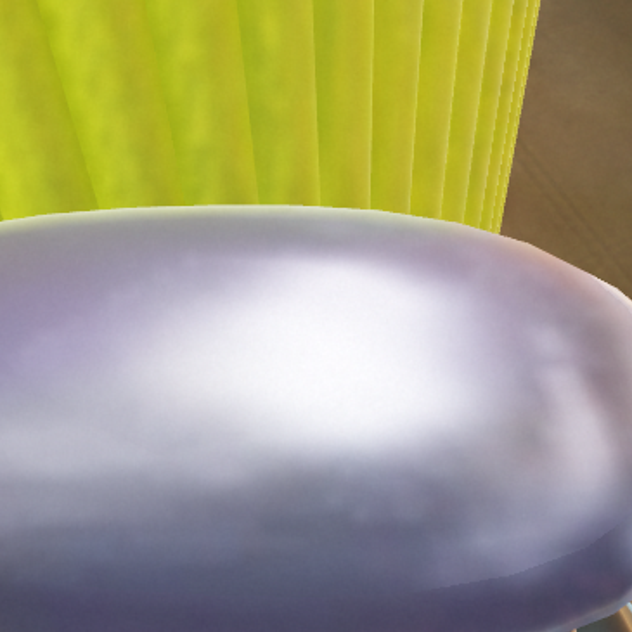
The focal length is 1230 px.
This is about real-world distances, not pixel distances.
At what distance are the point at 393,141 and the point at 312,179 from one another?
0.015 m

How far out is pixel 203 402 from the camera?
6.7cm

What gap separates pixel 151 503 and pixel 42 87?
59 mm

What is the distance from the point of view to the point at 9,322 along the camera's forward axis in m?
0.069

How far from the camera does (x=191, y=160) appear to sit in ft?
0.431

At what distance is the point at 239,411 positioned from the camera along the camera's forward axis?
0.219 feet

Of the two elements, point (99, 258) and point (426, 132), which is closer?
point (99, 258)

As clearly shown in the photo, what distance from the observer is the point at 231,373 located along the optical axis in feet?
0.224

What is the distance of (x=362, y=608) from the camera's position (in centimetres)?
6.5

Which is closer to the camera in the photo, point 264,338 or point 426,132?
point 264,338

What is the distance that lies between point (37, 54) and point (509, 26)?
0.290ft

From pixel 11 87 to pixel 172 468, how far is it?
5.6cm

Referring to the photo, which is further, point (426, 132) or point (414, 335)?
point (426, 132)

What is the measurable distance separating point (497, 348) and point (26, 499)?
28 millimetres

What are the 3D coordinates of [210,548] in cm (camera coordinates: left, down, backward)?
(0.6, 1.2, -6.4)

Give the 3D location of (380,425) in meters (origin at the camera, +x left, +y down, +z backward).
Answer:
(-0.004, 0.006, -0.067)

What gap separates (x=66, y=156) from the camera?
12.0 centimetres

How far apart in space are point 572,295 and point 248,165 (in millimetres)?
68

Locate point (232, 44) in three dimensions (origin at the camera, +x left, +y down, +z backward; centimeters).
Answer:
(0.8, -2.7, -12.3)

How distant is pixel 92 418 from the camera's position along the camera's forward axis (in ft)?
0.216

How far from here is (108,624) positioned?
6.5 cm
